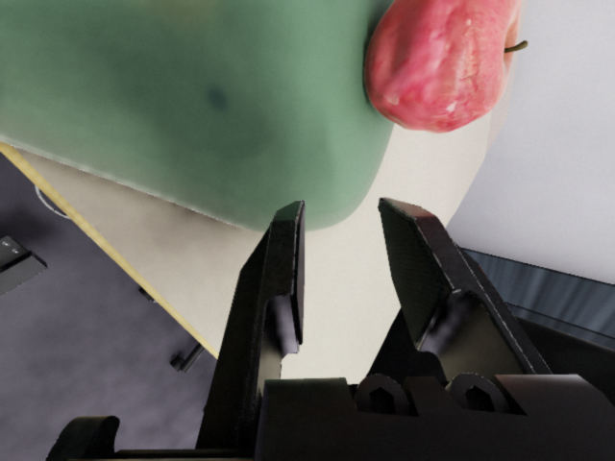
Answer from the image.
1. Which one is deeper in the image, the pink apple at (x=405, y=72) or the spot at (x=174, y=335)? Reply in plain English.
The spot at (x=174, y=335) is the farther one.
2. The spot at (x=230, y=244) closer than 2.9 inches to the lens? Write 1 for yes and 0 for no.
0
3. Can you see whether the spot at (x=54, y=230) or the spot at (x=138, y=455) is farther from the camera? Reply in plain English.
Looks like the spot at (x=54, y=230).
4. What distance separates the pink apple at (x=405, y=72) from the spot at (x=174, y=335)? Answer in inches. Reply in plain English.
About 44.2 inches, straight-line.
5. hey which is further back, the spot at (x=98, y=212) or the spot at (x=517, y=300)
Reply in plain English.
The spot at (x=517, y=300), I'd say.
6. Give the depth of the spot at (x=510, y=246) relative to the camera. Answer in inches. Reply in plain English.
It's about 32.2 inches away.
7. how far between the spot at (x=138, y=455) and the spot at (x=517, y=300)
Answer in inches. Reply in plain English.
It comes to 47.2 inches.
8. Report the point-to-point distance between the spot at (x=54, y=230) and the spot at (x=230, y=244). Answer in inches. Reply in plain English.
Straight line: 32.3 inches.
